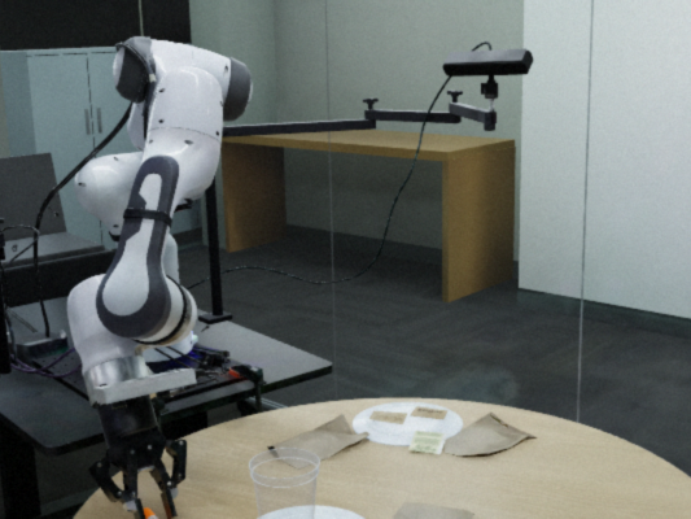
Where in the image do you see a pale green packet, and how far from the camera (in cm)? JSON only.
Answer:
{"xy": [429, 439], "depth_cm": 159.0}

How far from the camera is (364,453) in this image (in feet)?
5.134

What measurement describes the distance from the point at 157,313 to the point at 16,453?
61.95 inches

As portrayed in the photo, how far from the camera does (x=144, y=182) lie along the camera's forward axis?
1345 mm

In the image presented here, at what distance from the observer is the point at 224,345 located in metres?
2.064

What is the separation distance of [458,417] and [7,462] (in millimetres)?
1481

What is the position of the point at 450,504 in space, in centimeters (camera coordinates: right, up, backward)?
(15.0, -34.9, -139.1)

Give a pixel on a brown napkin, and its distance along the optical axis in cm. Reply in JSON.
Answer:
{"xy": [502, 437], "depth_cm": 160.5}

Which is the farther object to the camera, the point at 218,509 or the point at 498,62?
the point at 498,62

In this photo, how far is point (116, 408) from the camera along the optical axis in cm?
128.6

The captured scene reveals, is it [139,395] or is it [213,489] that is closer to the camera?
[139,395]

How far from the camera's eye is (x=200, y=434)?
1.659 meters

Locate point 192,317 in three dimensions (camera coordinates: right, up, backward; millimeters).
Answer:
(-220, -83, -1397)

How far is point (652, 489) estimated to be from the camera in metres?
1.417

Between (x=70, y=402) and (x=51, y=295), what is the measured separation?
736 millimetres

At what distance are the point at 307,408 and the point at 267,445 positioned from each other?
17.1 centimetres

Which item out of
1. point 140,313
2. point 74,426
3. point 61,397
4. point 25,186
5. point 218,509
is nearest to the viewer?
point 140,313

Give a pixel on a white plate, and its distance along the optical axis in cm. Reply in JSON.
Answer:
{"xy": [363, 422], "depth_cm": 167.2}

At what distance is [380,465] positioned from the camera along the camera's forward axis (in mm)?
1521

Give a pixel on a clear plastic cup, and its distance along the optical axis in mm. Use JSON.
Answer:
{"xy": [274, 483], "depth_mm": 1214}

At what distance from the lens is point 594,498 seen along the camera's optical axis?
1395 millimetres
